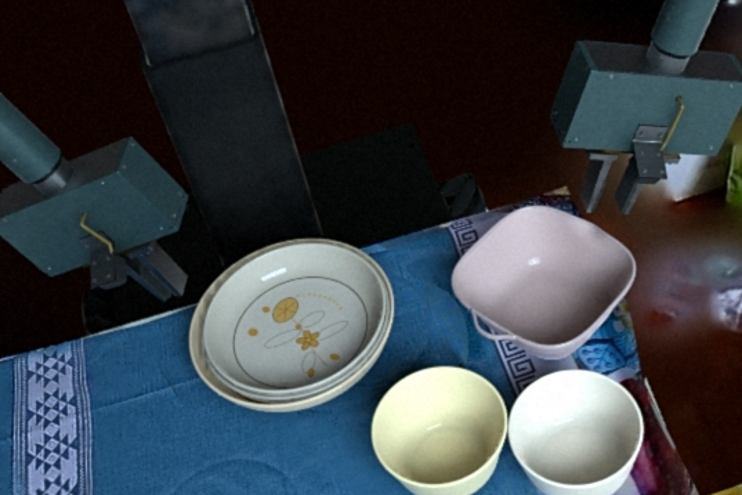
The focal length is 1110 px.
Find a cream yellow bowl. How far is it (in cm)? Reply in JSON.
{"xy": [448, 445], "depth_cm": 99.9}
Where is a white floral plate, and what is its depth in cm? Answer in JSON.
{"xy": [252, 328], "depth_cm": 111.7}
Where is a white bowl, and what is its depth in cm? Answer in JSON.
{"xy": [549, 429], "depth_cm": 99.5}
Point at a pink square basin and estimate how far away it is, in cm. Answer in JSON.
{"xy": [564, 271], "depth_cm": 112.9}
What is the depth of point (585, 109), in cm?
93.1
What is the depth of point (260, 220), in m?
1.462
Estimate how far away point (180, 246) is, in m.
1.811
